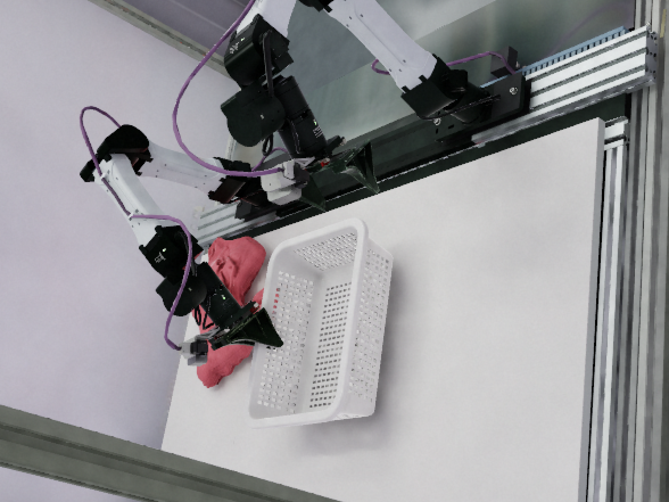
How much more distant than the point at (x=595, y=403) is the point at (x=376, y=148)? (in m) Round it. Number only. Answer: 0.6
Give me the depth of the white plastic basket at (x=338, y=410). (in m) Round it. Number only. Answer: 1.6
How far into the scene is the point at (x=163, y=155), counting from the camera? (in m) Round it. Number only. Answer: 2.0
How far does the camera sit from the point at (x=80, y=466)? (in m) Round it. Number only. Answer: 0.8
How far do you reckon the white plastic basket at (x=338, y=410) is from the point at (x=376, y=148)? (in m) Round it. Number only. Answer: 0.6
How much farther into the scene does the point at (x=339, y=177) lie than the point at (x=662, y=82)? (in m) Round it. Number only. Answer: 0.5
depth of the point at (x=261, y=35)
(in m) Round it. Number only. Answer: 1.4
